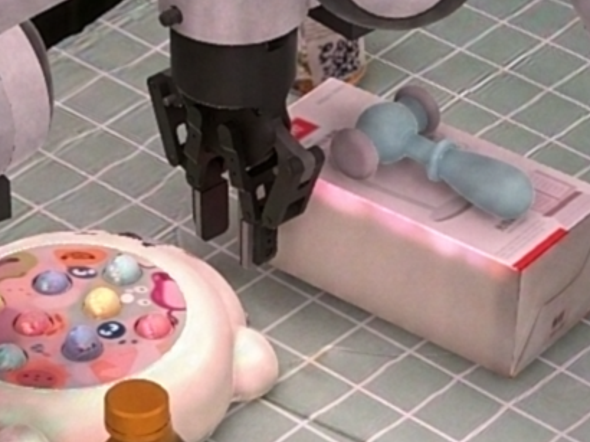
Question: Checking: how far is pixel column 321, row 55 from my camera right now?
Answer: roughly 1.97m

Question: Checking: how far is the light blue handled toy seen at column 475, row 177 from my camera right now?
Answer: roughly 1.72m

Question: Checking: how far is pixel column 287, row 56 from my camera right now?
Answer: roughly 1.69m

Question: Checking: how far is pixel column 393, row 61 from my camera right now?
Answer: roughly 2.02m

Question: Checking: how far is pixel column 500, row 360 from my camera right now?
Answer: roughly 1.73m

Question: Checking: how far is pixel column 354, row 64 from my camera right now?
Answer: roughly 1.98m

